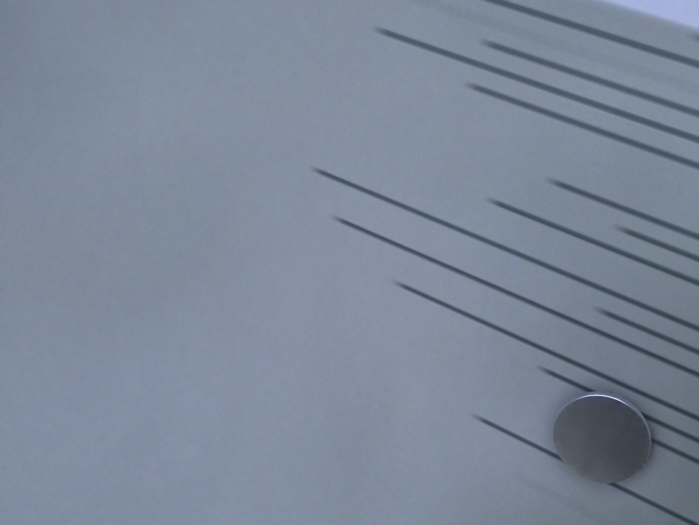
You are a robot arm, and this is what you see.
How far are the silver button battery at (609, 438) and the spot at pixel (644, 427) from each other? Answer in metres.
0.007 m.
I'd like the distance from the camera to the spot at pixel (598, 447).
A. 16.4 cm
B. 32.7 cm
A. 16.4 cm
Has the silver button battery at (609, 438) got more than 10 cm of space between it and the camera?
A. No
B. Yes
B. Yes
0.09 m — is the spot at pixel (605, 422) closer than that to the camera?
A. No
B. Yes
A. No
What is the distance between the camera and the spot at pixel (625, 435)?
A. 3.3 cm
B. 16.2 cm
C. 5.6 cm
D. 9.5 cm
B. 16.2 cm
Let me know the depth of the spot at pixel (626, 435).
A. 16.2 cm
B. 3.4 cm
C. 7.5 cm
A. 16.2 cm
